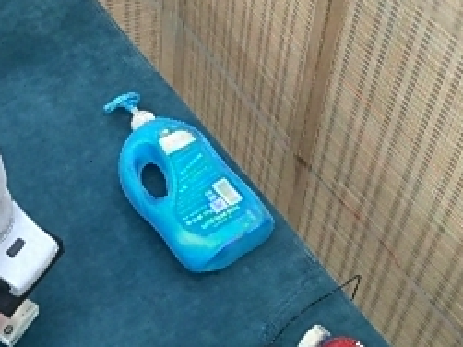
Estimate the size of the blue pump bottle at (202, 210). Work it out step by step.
Actual span ~ 22.0 cm
Endpoints: (134, 130), (241, 256)
Span in pixels = sqrt((241 - 134)**2 + (256 - 130)**2) = 165 px
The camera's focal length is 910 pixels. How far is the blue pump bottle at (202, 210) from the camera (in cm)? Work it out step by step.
Depth = focal length * actual span / span in pixels = 910 * 22.0 / 165 = 121.3 cm
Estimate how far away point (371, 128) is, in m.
1.427
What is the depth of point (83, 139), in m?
1.294
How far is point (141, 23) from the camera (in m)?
1.998
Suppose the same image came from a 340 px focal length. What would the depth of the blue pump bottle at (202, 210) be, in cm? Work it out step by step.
Depth = focal length * actual span / span in pixels = 340 * 22.0 / 165 = 45.3 cm
